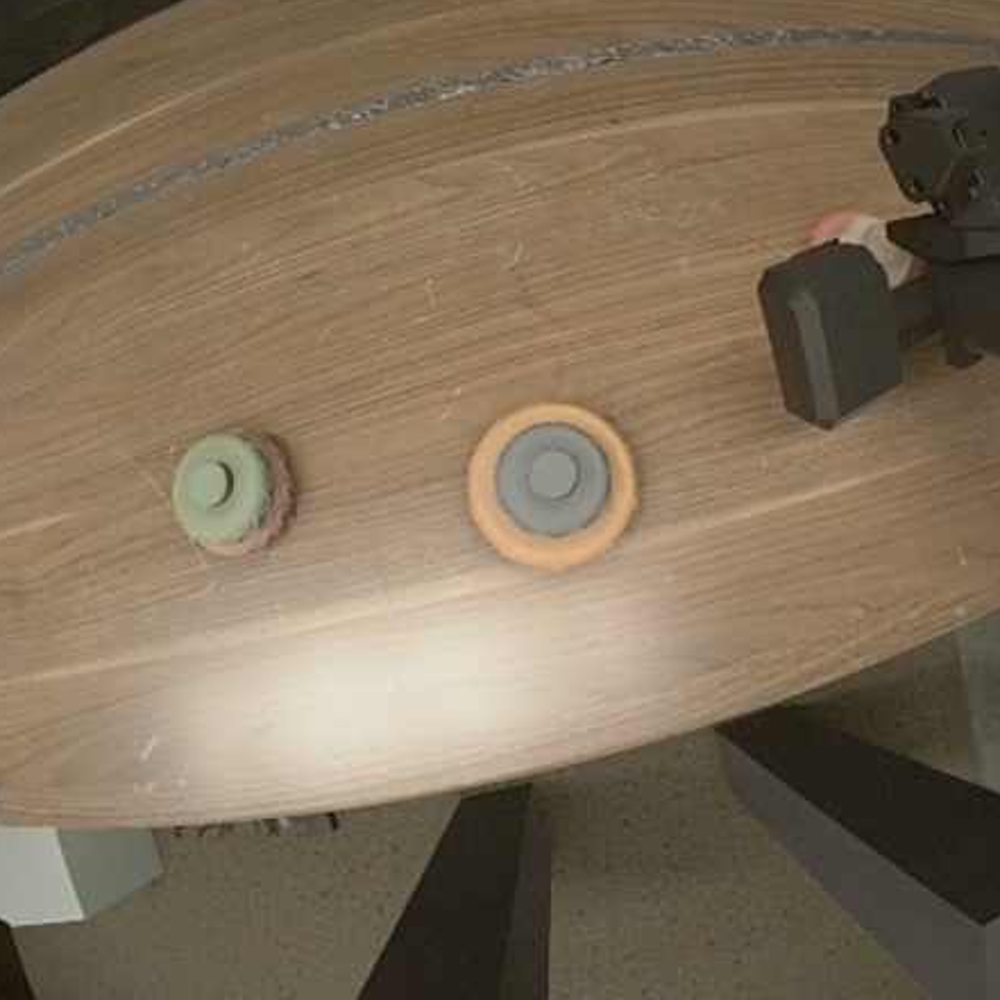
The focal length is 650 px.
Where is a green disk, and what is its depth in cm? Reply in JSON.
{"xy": [232, 500], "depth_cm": 32.8}
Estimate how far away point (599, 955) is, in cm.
103.7
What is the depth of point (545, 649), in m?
0.348
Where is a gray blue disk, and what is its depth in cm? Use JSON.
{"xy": [547, 465], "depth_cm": 32.5}
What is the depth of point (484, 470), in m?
0.352
